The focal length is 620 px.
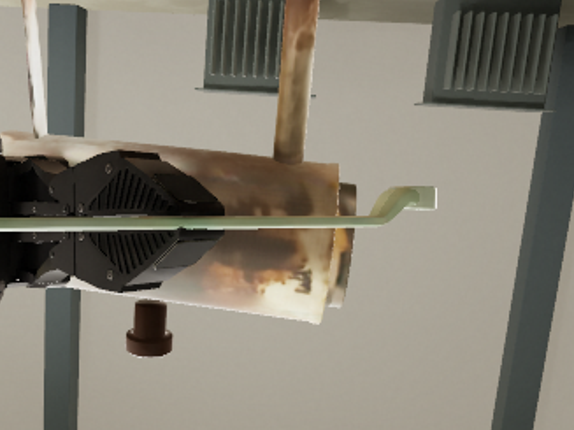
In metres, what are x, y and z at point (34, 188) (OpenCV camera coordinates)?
(-0.137, -0.014, 0.320)

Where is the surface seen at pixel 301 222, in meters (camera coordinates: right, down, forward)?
(0.005, 0.003, 0.271)

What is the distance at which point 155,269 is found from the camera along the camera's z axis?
0.262m

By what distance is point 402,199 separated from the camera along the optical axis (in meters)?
0.296

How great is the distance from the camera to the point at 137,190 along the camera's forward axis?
0.261 m

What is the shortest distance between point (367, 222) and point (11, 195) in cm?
19.1

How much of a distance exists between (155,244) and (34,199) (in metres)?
0.108

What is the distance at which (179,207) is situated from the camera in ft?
0.800

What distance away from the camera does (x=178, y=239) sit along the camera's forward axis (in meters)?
0.245

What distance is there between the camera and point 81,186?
284mm

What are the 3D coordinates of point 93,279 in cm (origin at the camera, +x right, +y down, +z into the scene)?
(-9.1, 3.0, 27.9)

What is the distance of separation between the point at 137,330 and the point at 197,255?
1.502ft

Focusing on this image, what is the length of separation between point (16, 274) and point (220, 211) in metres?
0.140

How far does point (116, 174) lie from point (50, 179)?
59 mm

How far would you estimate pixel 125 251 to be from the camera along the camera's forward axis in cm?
26.7

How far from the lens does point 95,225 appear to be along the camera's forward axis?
0.227 metres

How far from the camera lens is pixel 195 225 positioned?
24.7 cm
